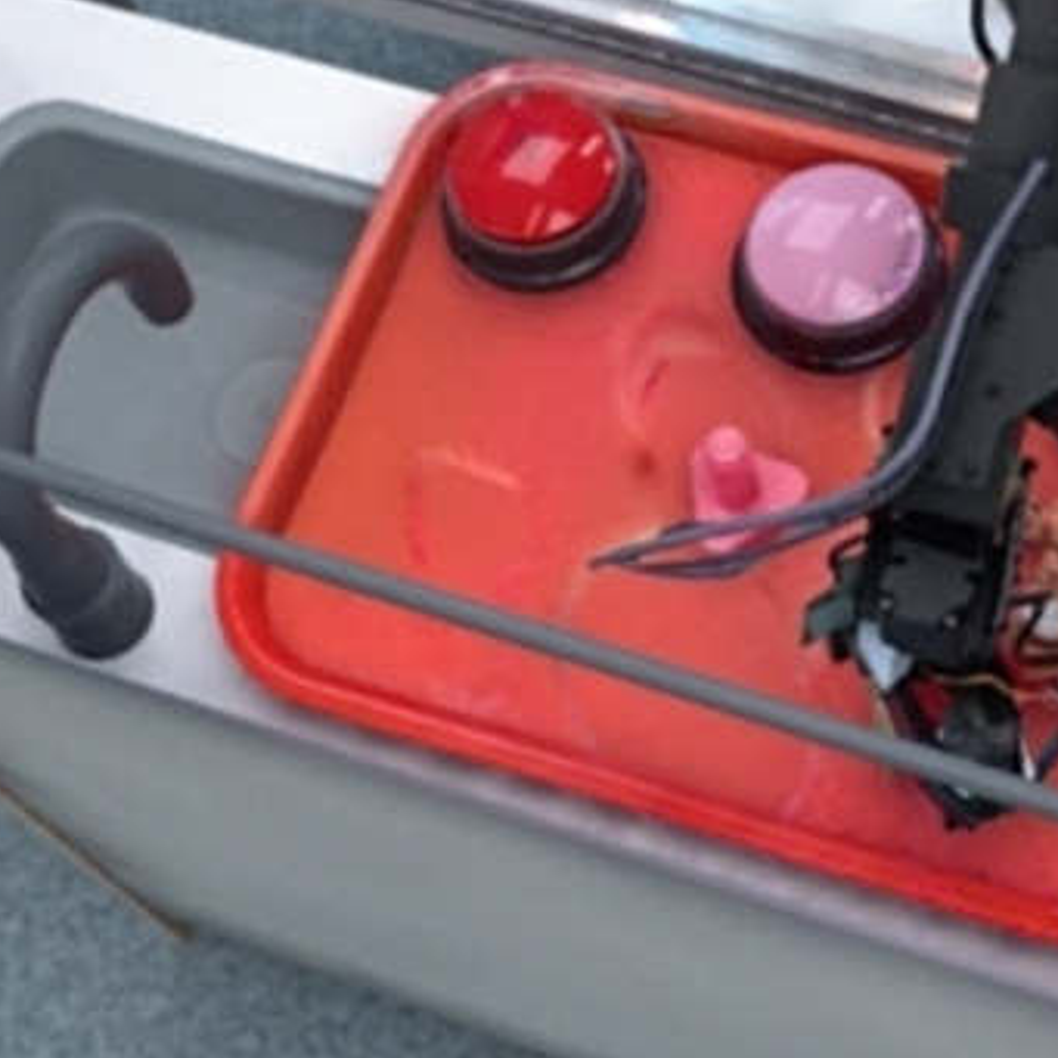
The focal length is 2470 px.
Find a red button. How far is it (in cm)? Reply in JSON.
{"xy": [538, 190], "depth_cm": 100.2}
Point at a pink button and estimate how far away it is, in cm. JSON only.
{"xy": [845, 240], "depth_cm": 97.3}
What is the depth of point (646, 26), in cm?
103.8
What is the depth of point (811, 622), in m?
0.784
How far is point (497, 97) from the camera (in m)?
1.056
